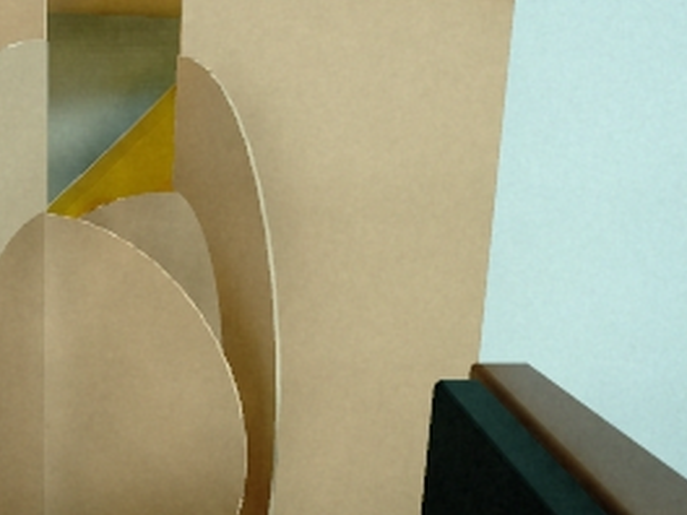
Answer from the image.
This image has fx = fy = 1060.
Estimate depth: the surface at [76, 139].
The surface at [76, 139] sits about 20.5 cm away.

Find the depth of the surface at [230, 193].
Roughly 10.5 cm from the viewpoint.

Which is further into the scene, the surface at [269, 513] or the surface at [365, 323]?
The surface at [365, 323], I'd say.

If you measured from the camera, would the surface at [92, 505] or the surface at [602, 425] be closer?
The surface at [602, 425] is nearer.

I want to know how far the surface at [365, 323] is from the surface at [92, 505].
It comes to 5.3 cm.

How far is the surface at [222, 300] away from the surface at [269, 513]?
Straight line: 2.3 cm.

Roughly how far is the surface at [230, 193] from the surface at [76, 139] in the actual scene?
Close to 11.0 cm.

